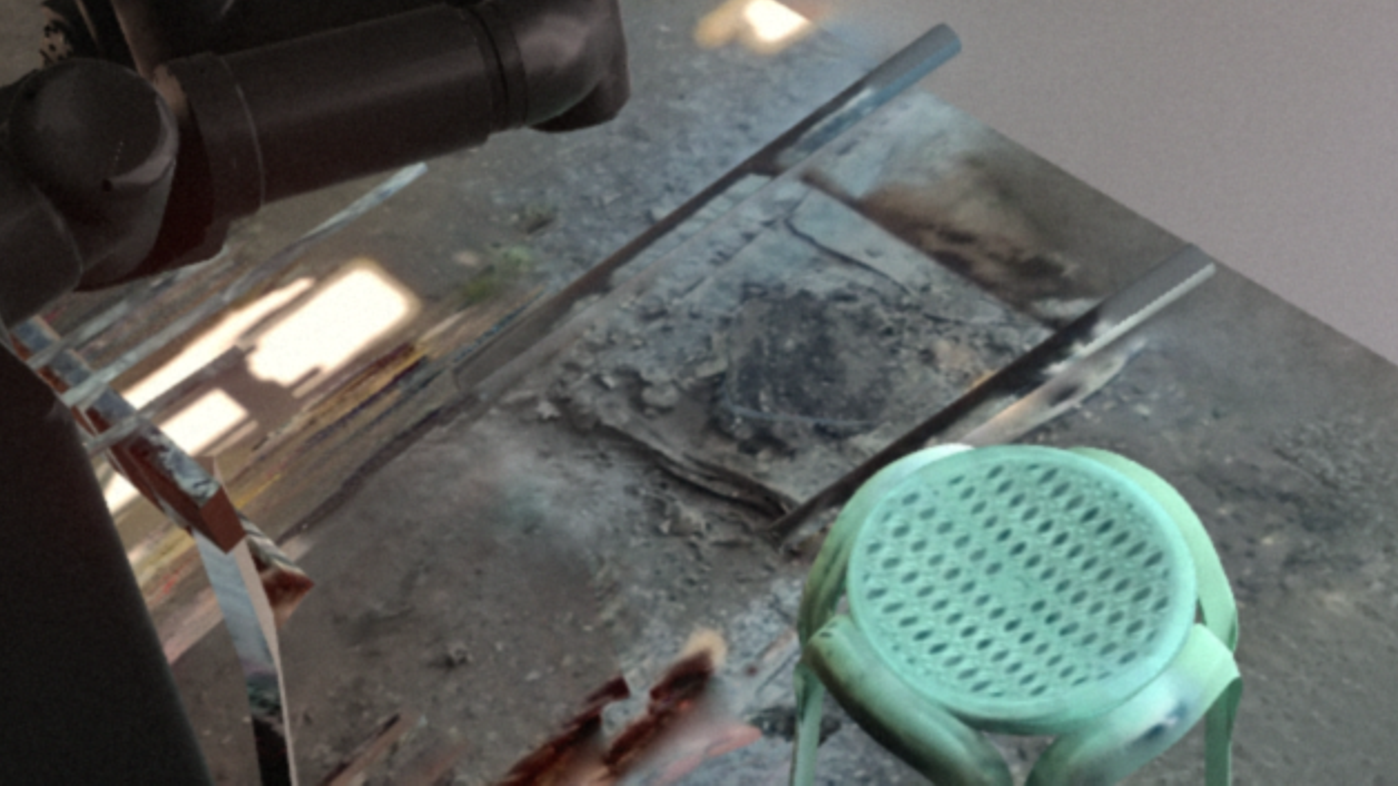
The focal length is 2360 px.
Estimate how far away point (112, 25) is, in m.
1.520
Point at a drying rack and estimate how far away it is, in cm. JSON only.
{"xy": [161, 473], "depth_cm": 161.5}
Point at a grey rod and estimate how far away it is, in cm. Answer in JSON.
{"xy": [225, 292], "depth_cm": 171.9}
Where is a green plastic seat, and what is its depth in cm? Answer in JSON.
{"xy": [929, 573], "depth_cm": 185.0}
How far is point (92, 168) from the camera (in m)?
1.198
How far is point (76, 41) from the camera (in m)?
1.530
